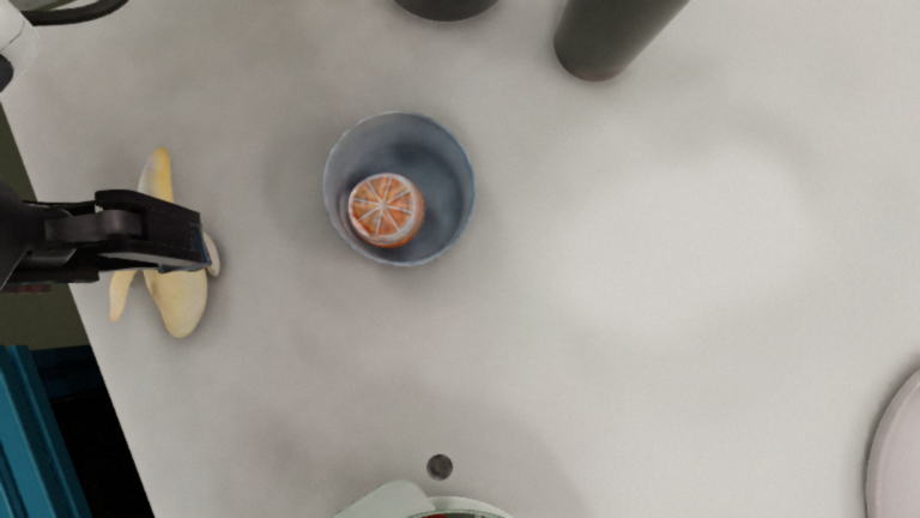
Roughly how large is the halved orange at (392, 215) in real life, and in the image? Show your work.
Physical span ≈ 5.7 cm
Opposite edges: (359, 182), (414, 237)
Apparent span = √((414 - 359)² + (237 - 182)²) = 78 px
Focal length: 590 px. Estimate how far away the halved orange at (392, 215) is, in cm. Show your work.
Distance from the camera = focal length · physical span / apparent span = 590 · 5.7 / 78 = 43.1 cm
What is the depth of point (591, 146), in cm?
49.0
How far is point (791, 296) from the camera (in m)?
0.488
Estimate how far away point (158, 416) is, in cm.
45.3
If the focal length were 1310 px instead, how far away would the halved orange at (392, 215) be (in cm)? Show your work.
Distance from the camera = focal length · physical span / apparent span = 1310 · 5.7 / 78 = 95.7 cm
